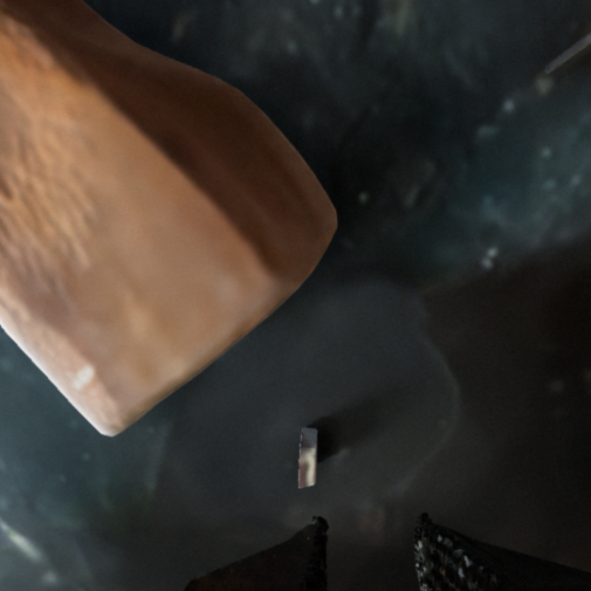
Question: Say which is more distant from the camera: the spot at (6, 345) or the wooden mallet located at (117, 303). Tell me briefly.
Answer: the spot at (6, 345)

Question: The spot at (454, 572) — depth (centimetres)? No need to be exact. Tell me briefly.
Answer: 14 centimeters, roughly.

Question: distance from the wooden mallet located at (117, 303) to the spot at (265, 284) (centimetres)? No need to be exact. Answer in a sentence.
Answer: I'd say 4 centimeters.

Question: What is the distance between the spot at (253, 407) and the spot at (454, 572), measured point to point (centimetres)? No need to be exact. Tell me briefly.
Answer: Looks like 12 centimeters.

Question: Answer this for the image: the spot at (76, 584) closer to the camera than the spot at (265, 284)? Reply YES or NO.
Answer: NO

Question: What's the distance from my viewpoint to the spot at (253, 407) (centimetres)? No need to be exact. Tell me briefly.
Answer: Estimated at 25 centimeters.

